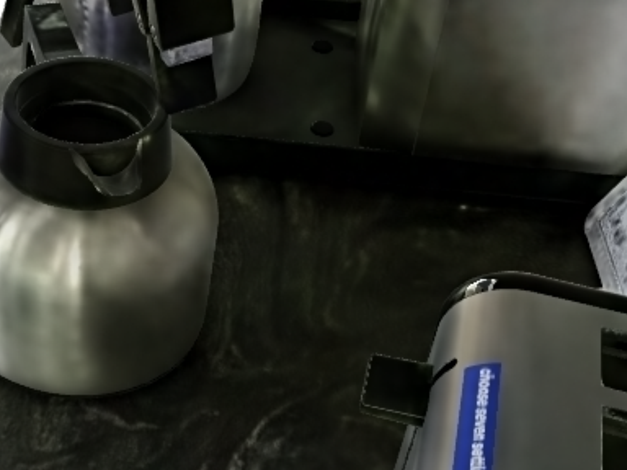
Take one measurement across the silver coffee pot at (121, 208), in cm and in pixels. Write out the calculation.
True size ≈ 20.2 cm
Opposite edges: (54, 396), (106, 59)
Size in the image = √((106 - 54)² + (396 - 59)²) = 341 px
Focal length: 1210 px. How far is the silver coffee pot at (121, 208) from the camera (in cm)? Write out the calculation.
Depth = focal length · true size / size in the image = 1210 · 20.2 / 341 = 71.7 cm
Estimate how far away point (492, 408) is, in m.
0.494
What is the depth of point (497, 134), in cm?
85.6
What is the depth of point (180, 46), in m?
0.417
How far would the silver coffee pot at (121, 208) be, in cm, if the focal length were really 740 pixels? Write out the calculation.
Depth = focal length · true size / size in the image = 740 · 20.2 / 341 = 43.8 cm
